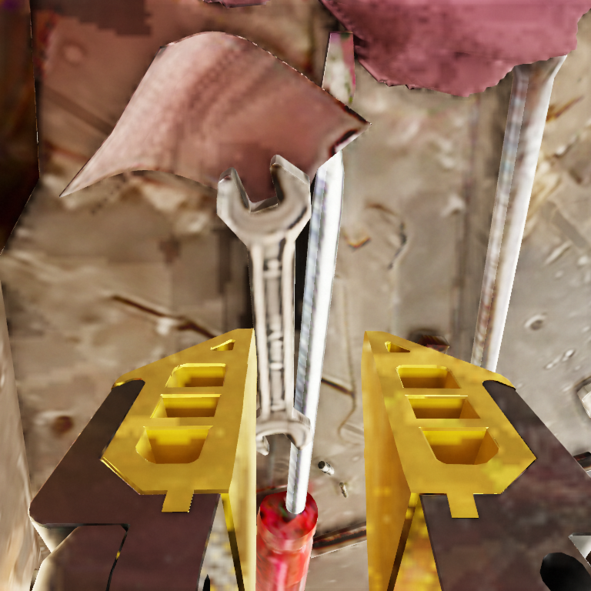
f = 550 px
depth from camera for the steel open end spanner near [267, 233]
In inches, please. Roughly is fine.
5
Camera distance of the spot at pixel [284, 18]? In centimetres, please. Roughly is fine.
11
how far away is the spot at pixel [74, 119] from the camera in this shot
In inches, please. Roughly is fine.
4
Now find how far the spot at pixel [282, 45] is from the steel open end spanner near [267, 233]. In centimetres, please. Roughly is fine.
4
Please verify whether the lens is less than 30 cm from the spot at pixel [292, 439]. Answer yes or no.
yes
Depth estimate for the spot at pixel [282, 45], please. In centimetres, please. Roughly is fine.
11
